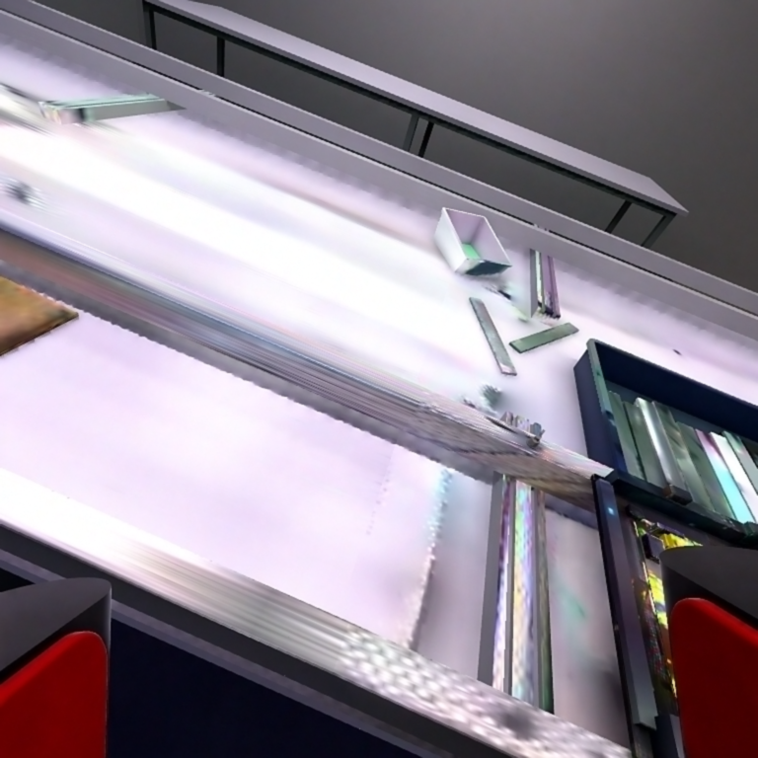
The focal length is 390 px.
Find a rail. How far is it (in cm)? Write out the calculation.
Location: (494, 453)
Edges: (289, 382), (307, 338)
Apparent span = √((307 - 289)² + (382 - 338)²) = 48 px
Actual span ≈ 4.8 cm
Depth = focal length × actual span / apparent span = 390 × 4.8 / 48 = 39.0 cm
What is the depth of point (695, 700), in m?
0.063
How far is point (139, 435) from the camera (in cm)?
33.6
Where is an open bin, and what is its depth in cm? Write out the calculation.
Location: (464, 232)
Edges: (446, 208), (491, 278)
Apparent span = √((491 - 446)² + (278 - 208)²) = 83 px
Actual span ≈ 17.5 cm
Depth = focal length × actual span / apparent span = 390 × 17.5 / 83 = 82.2 cm
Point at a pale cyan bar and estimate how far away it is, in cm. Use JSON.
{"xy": [722, 476], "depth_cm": 50.6}
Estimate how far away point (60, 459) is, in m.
0.304
